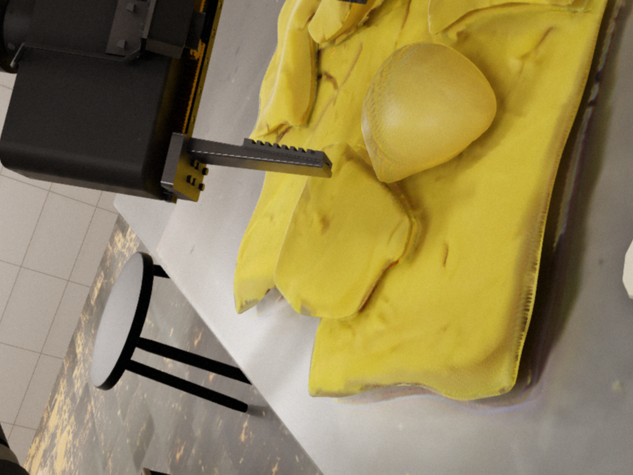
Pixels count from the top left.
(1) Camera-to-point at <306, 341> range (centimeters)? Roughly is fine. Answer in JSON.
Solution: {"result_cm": 59}
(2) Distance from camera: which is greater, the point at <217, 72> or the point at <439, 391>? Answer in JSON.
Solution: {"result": "point at <217, 72>"}
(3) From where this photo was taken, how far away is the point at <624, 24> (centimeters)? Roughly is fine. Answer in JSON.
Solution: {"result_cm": 39}
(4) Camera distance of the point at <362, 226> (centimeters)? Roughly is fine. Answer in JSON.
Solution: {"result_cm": 49}
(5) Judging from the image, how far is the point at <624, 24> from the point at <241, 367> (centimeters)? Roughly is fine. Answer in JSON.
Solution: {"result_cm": 39}
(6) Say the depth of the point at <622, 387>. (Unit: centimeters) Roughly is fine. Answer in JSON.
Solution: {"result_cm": 32}
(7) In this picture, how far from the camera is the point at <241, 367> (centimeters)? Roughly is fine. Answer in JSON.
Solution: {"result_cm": 68}
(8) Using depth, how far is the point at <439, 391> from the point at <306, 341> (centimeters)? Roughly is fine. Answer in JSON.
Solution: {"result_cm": 20}
